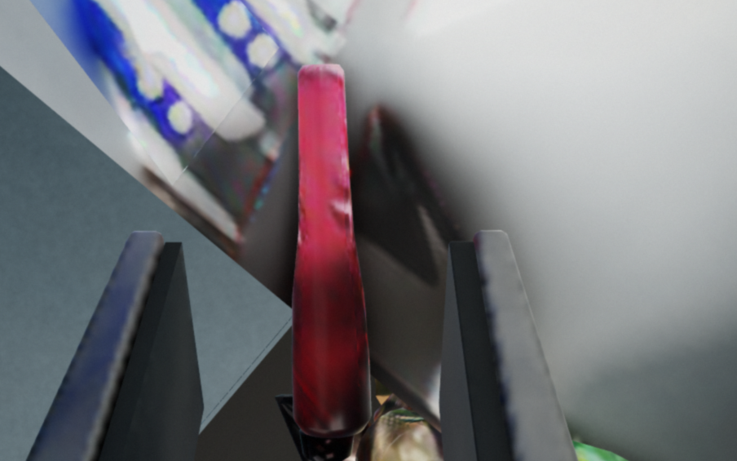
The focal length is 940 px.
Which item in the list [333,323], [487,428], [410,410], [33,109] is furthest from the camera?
[33,109]

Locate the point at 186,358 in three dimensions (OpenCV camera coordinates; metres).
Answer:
(-0.023, 0.016, 0.117)

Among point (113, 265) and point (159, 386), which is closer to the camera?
point (159, 386)

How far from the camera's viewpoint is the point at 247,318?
1.826ft

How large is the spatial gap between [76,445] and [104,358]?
12 mm

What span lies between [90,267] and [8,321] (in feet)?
0.199

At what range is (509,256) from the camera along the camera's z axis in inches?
4.33

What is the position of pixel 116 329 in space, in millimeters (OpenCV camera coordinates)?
(-27, 10, 99)

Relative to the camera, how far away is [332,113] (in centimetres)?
14.5

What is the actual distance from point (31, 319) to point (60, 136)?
11.1 centimetres

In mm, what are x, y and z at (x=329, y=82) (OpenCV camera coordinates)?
(-6, -23, 144)

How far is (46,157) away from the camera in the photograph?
0.539 metres

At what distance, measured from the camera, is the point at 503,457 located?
0.086 metres

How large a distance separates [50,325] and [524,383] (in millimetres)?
510

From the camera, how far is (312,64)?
144mm

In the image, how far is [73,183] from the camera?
1.777 ft

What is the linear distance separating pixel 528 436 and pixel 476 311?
20 millimetres

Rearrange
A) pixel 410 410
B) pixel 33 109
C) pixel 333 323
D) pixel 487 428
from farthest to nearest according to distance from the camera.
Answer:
pixel 33 109 > pixel 410 410 > pixel 333 323 > pixel 487 428

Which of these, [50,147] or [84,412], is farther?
[50,147]

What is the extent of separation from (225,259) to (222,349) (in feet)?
0.182

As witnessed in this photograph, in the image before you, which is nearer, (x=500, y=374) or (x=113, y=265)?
(x=500, y=374)

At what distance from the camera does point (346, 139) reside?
0.147 meters

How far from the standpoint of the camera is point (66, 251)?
0.549 m
